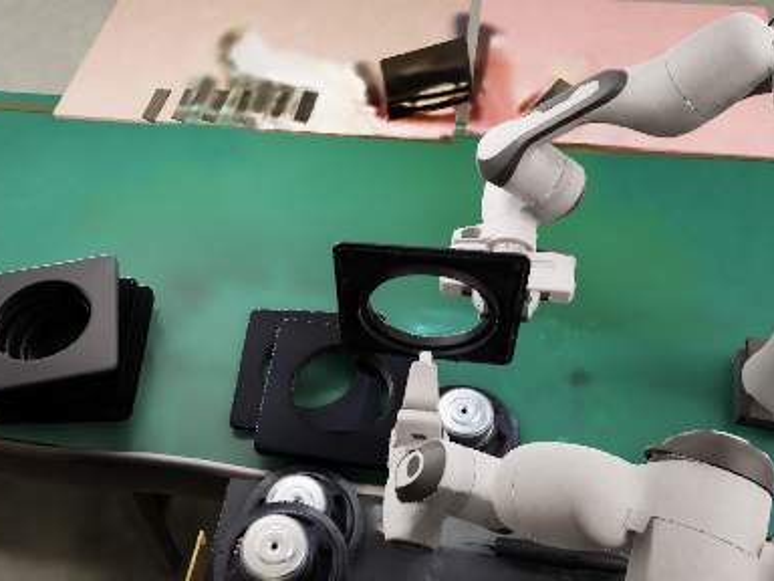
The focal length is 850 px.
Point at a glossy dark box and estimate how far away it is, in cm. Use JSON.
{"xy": [430, 81], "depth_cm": 205.8}
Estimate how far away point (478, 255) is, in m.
1.17
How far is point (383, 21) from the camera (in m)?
2.35
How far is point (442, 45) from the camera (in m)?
2.15
